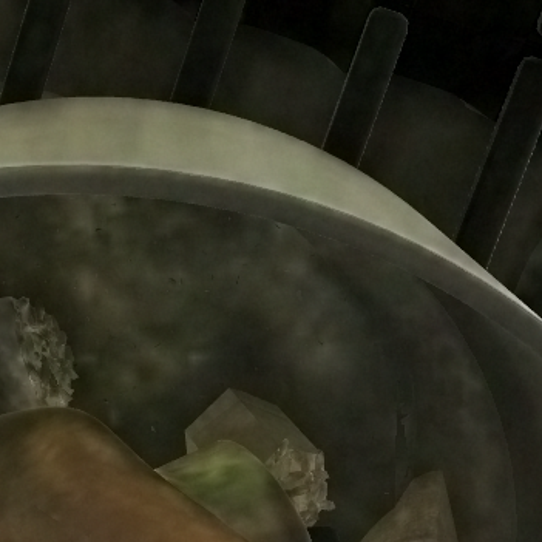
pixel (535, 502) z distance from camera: 26.9 centimeters.
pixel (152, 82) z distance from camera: 32.4 centimeters.
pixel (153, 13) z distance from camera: 31.9 centimeters.
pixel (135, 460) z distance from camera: 16.3 centimeters.
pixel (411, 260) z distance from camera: 15.9 centimeters.
